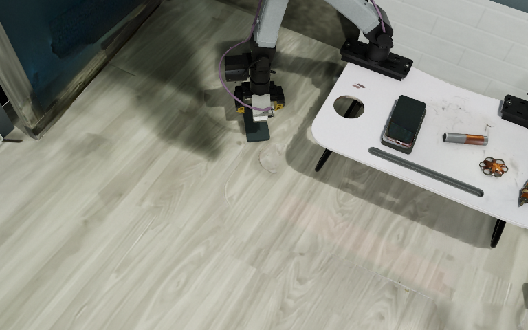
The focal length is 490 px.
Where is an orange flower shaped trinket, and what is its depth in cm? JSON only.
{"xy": [496, 168], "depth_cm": 118.9}
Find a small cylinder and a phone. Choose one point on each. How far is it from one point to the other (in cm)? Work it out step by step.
Small cylinder: at (457, 136), depth ≈ 123.5 cm
Phone: at (410, 116), depth ≈ 125.5 cm
Offset across the image ≈ 12.5 cm
Depth offset = 125.5 - 123.5 = 2.0 cm
Total distance = sqrt(offset across the image^2 + depth offset^2) = sqrt(12.5^2 + 2.0^2) = 12.7 cm
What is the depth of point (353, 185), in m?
1.461
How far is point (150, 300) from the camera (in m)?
1.237
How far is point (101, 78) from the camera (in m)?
1.663
